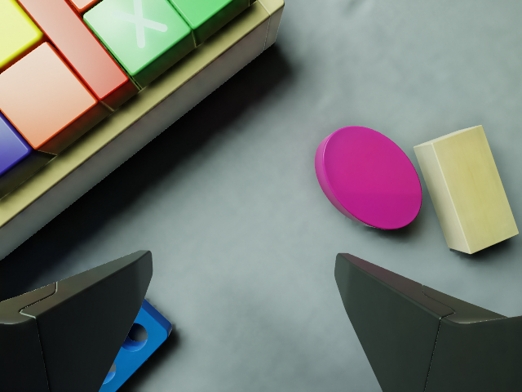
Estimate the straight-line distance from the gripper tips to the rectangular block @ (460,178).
11.6 cm
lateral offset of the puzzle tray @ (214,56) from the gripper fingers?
1.2 cm to the left
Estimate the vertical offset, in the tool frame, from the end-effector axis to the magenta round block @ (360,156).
3.8 cm up
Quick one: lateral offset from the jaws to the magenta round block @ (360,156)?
5.6 cm to the right
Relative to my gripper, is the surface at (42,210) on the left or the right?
left
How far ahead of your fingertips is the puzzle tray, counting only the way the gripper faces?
2.6 cm
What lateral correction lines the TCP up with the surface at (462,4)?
12.3 cm to the right
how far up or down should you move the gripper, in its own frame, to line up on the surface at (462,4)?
11.9 cm up
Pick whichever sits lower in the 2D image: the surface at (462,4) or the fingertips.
the fingertips
